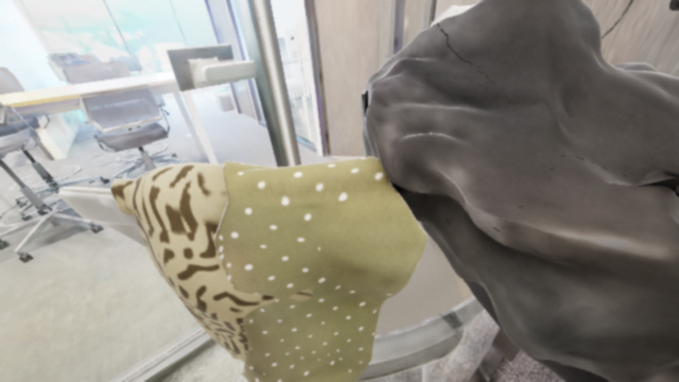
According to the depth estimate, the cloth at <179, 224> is twelve centimetres from the camera.
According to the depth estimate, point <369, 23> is two hundred eight centimetres from the camera.
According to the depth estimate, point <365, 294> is fifteen centimetres from the camera.
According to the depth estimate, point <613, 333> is ten centimetres from the camera.
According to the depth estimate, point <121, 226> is twenty-one centimetres from the camera.
